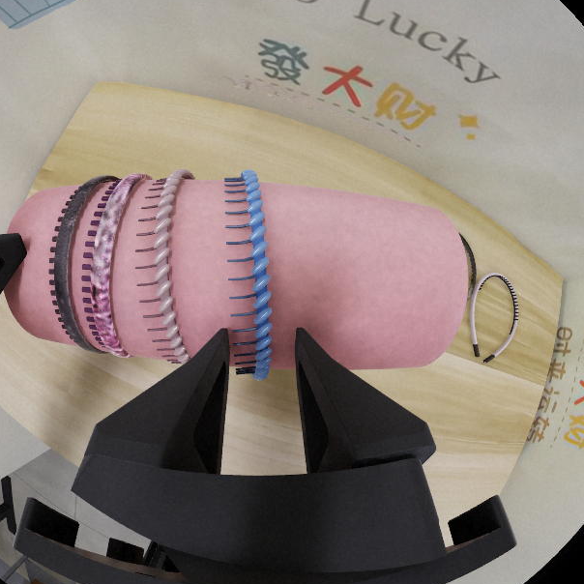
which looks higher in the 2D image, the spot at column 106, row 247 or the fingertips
the spot at column 106, row 247
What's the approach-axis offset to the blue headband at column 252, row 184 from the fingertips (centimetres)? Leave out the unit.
4.0
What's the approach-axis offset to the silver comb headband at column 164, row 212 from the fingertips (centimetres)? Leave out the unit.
2.4
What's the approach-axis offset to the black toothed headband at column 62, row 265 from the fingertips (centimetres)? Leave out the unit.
0.8
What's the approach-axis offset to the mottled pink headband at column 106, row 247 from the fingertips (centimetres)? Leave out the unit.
1.2
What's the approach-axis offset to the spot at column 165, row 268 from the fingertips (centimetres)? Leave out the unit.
0.7
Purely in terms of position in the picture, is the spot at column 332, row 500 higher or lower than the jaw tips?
lower
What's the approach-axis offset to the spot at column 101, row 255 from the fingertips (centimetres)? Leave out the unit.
1.0
